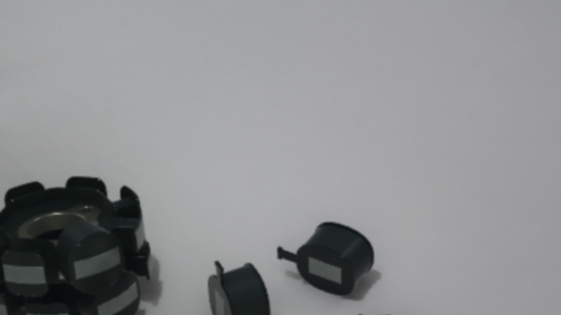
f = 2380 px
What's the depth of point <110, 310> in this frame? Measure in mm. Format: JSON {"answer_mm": 1151}
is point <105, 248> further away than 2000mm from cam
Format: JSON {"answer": false}
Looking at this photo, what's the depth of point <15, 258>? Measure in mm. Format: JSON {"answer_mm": 1121}
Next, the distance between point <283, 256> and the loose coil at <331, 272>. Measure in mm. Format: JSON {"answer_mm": 28}
